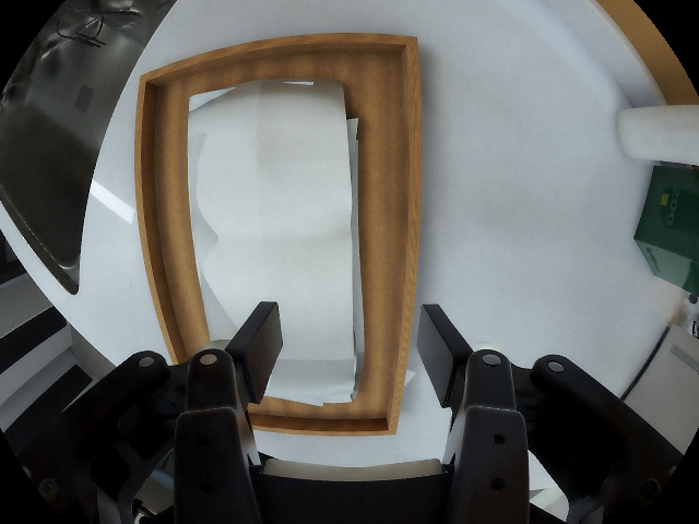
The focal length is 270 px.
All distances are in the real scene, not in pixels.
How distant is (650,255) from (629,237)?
5.0 centimetres

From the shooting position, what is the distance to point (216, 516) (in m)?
0.020

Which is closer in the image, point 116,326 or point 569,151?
point 569,151

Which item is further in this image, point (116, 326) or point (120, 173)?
point (116, 326)

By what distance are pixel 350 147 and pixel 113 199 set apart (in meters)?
0.227

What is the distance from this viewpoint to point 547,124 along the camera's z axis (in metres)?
0.163

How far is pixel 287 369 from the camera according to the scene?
19.5cm

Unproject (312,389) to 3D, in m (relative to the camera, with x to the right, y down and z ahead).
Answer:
(-0.030, 0.106, 0.203)

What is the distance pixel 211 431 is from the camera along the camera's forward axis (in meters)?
0.034

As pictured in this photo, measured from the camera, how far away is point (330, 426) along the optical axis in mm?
224

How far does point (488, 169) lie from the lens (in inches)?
6.94

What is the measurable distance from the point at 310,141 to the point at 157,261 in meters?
0.155

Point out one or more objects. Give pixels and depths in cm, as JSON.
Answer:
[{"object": "wooden tray wall", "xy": [312, 43], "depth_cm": 12.9}, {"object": "white paper roll", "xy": [624, 143], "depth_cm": 15.3}, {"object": "white paper towel", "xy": [250, 219], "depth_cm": 16.6}]

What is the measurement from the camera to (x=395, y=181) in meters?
0.172

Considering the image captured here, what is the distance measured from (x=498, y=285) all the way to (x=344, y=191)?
15.1 cm

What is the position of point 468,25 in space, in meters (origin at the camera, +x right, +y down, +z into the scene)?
(0.096, -0.193, 0.140)

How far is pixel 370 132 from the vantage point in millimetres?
163
